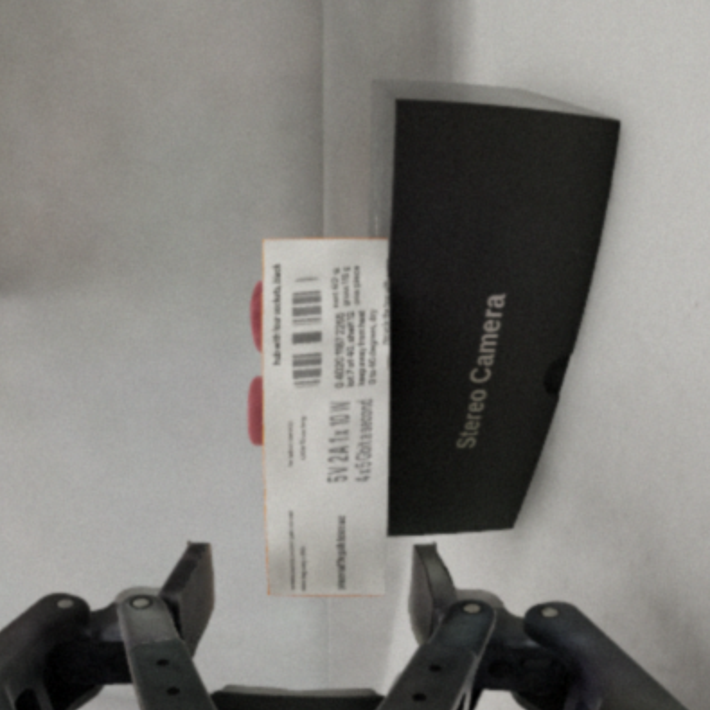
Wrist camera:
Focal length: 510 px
What's the camera depth reading for the spot at (489, 227) (cm)?
15.7 centimeters.
Depth estimate for the spot at (585, 655), please. (Unit: cm)
8.6 centimeters.
Tell me how far into the scene the spot at (268, 514) sits, measured from the camera. (Unit: cm)
16.8 centimeters.
Say which is more distant from the camera: the spot at (241, 346) or the spot at (594, 54).
The spot at (241, 346).
What's the distance to the spot at (401, 331) from the camera position (cm)?
17.8 centimeters.
Can you tell how far the spot at (299, 58) is from the camera (cm)?
34.7 centimeters.
Quick check: how far is the spot at (489, 227) from the spot at (241, 346) (cm)?
35.0 centimeters.
How far apart, point to point, are the spot at (268, 514) and the spot at (585, 655) (cm)?
11.2 centimeters.
